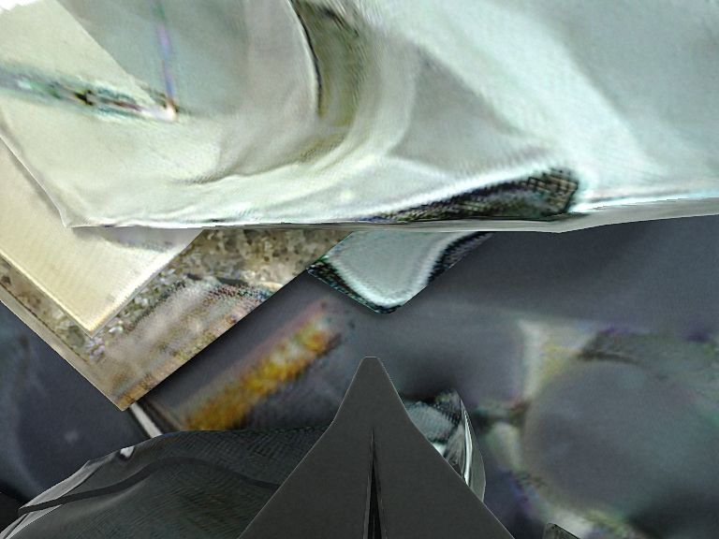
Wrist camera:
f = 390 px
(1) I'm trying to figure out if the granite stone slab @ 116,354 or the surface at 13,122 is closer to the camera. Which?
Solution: The surface at 13,122.
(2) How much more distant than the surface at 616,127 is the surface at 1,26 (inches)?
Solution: Around 1.6 inches.
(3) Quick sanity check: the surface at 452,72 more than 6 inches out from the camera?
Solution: Nope.
